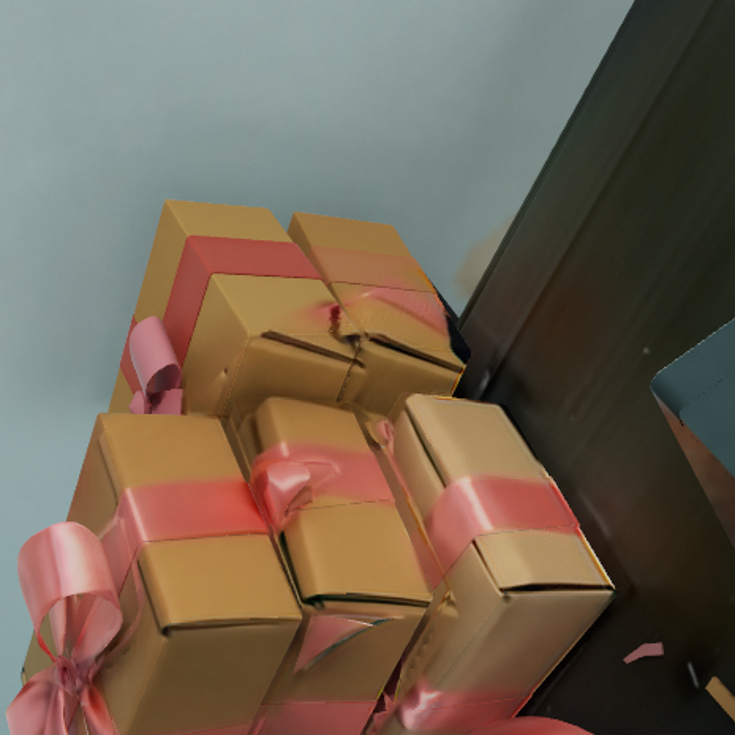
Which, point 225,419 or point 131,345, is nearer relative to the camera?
point 225,419

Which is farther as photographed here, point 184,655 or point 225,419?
point 225,419

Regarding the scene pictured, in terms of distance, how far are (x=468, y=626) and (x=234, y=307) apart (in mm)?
126

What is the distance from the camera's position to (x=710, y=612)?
345 mm

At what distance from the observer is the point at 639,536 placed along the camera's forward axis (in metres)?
0.371

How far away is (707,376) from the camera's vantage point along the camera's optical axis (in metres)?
0.129

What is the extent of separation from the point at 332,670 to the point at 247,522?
54 mm

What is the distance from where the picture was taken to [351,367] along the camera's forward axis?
0.403m

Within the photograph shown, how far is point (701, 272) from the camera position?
36.2 centimetres

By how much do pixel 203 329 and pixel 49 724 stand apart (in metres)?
0.138

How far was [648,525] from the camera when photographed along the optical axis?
0.368 metres

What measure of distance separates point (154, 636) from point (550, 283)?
0.193m

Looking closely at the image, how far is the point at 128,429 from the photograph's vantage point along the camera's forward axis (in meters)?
0.355

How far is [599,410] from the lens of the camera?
39.1cm

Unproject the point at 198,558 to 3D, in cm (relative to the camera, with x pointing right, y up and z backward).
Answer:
(-4.7, -5.3, -32.2)

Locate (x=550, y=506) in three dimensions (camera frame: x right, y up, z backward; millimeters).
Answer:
(60, -45, -383)
